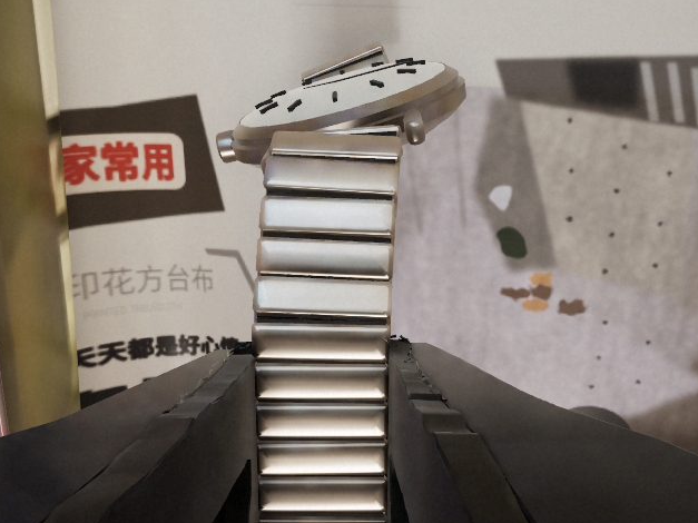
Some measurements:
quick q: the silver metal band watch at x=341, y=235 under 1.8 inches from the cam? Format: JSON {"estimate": false}
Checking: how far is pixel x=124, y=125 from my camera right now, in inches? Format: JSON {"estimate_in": 6.9}
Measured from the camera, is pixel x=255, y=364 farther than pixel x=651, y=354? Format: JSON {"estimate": false}
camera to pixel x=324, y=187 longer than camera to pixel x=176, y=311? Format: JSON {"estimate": false}
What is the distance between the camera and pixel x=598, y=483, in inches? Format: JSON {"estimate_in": 1.6}
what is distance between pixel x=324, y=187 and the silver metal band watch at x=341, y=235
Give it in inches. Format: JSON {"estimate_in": 0.2}
